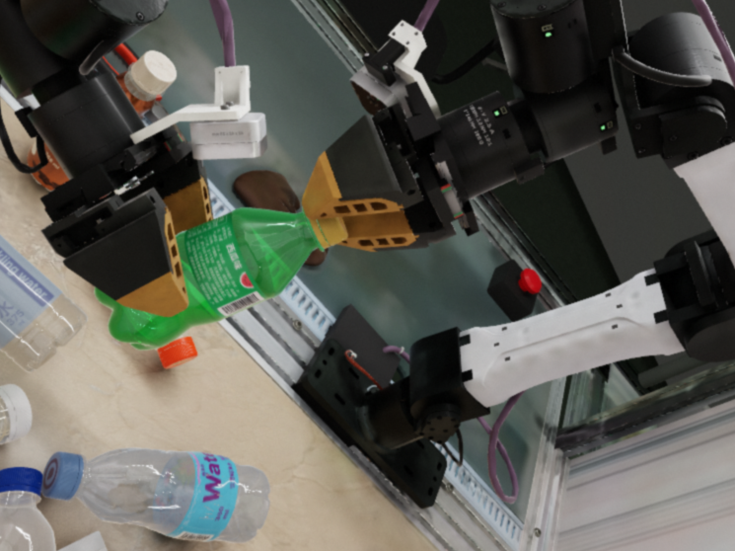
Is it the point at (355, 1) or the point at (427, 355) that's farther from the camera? The point at (355, 1).
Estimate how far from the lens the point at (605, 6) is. ~17 inches.
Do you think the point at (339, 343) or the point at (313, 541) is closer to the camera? The point at (313, 541).
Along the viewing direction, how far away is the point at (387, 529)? ~33 inches.
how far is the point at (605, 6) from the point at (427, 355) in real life ~17 inches.
